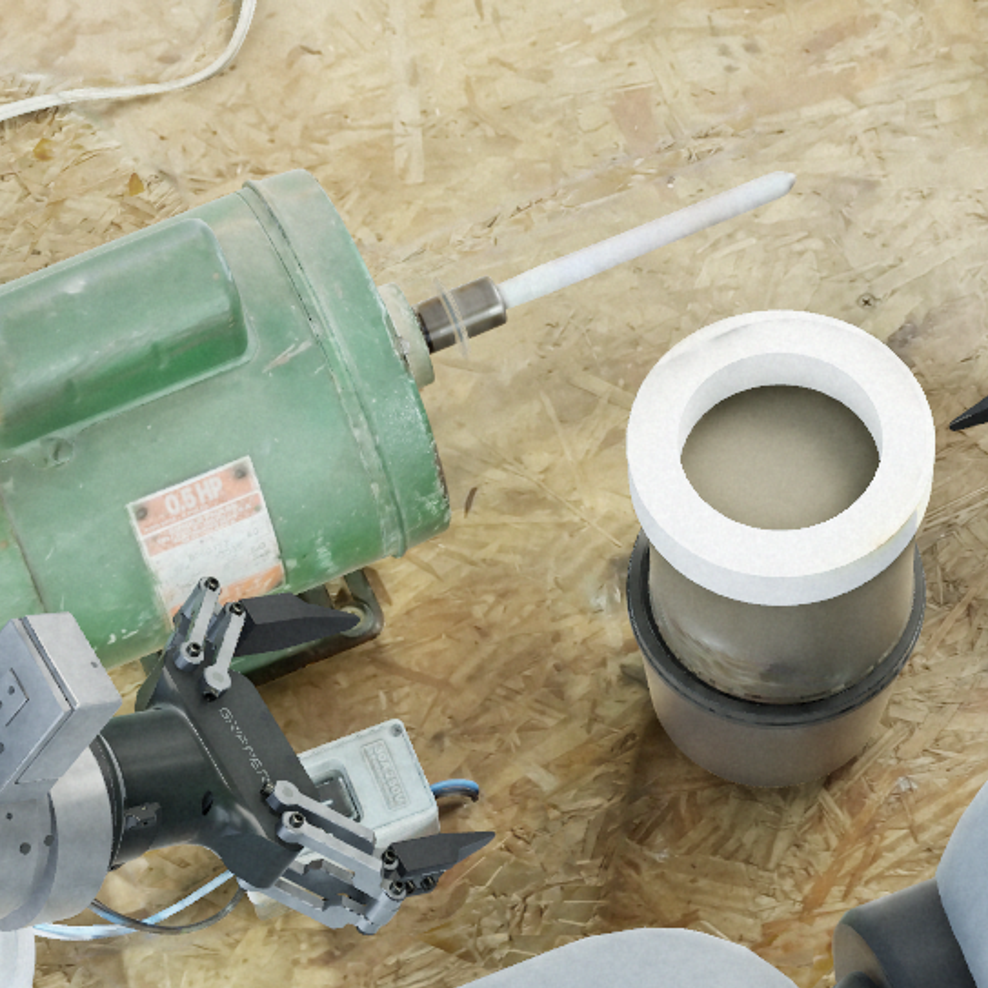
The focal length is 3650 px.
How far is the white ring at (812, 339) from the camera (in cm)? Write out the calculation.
True size ≈ 11.3 cm
Edges: (628, 458), (933, 458)
Size in the image = 933 - 628 = 305 px
Distance = focal length * true size / size in the image = 3650 * 11.3 / 305 = 135.2 cm
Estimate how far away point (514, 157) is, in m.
1.680
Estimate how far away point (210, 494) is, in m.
1.450
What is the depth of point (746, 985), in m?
0.921
